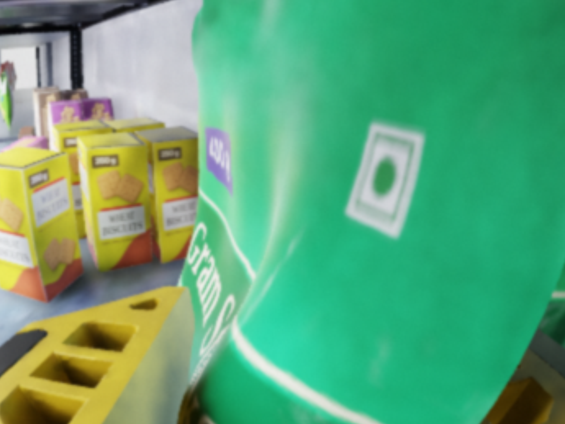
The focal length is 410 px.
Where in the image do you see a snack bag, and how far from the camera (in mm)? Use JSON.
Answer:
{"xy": [428, 144], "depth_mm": 36}

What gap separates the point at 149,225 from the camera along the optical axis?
52.2 centimetres

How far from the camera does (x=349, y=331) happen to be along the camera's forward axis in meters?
0.043

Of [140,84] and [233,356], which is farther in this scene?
[140,84]

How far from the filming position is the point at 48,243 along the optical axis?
0.419 meters

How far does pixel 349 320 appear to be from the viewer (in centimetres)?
4.3

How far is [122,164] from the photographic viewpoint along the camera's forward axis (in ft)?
1.549

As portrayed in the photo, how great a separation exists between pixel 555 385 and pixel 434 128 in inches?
1.69

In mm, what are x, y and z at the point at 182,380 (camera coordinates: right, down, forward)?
(-21, 38, 86)

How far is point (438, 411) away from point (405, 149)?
1.01 inches

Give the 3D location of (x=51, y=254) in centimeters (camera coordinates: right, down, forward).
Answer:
(-26.4, 5.8, 42.7)

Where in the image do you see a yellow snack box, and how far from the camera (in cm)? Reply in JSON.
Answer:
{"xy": [40, 193], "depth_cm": 39.6}

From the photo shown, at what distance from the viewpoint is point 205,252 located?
0.531ft

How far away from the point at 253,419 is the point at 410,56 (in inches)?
1.99

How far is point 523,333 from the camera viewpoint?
2.8cm

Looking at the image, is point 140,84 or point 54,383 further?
point 140,84

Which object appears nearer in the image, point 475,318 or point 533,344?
point 475,318

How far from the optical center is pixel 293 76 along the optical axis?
2.78 inches

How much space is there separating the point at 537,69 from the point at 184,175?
1.698 ft
